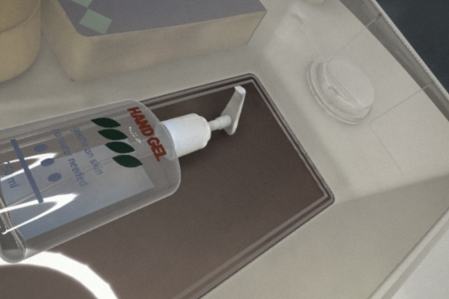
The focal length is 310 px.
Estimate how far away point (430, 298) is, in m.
0.288
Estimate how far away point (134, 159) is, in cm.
18.0
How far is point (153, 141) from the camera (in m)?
0.190
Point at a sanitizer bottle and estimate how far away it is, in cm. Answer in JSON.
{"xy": [10, 167], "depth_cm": 15.3}
